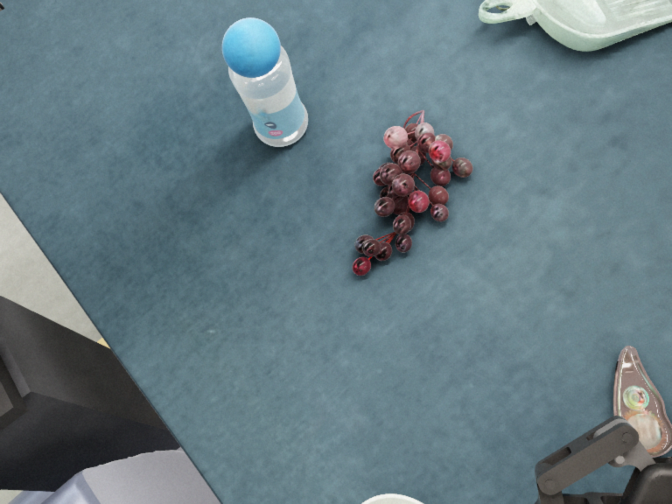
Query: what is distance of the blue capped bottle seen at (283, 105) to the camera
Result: 606 mm
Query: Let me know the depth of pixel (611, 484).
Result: 508 mm
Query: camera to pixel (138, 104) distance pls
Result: 713 mm
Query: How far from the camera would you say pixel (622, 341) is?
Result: 547 mm
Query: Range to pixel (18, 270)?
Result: 1533 mm
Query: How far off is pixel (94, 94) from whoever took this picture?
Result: 727 mm
